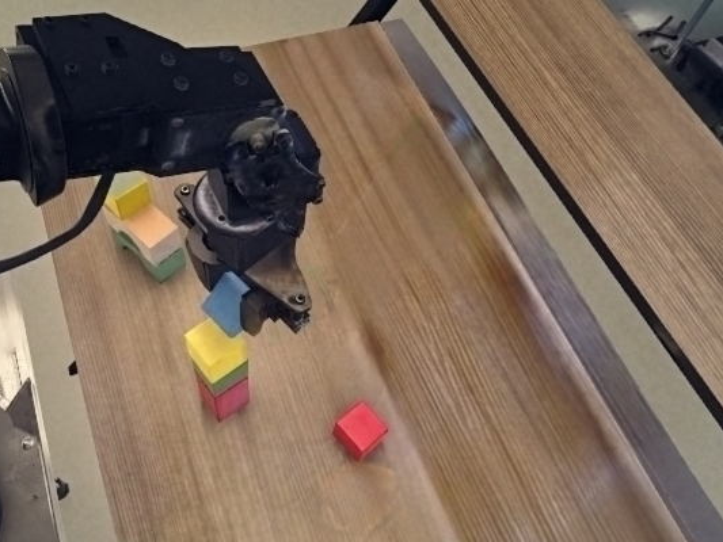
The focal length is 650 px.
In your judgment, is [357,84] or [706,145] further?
[357,84]

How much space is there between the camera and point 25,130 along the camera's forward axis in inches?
7.56

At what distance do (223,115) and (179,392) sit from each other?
342 millimetres

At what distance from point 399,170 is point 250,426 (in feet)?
0.980

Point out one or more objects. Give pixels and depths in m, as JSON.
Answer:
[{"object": "green arch block", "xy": [168, 270], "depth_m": 0.556}, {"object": "red block", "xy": [225, 405], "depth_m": 0.487}, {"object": "red cube", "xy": [364, 434], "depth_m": 0.492}, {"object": "yellow block", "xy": [216, 359], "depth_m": 0.409}]

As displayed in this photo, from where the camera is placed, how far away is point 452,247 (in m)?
0.625

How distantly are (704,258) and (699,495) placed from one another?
19.2 cm

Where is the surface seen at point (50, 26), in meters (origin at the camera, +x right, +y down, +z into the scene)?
(-0.104, -0.082, 0.213)

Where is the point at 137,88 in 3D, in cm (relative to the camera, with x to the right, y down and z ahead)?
(-7.5, -6.1, 21.4)

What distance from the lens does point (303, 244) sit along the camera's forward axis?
60.3 cm

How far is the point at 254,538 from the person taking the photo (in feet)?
1.554

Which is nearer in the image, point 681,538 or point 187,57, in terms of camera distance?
point 187,57

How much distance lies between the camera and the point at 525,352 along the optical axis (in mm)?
580

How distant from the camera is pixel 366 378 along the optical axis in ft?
1.795

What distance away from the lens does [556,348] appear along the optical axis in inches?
23.07

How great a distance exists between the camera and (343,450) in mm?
515

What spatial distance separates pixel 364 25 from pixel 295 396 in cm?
45.8

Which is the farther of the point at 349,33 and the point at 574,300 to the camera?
the point at 349,33
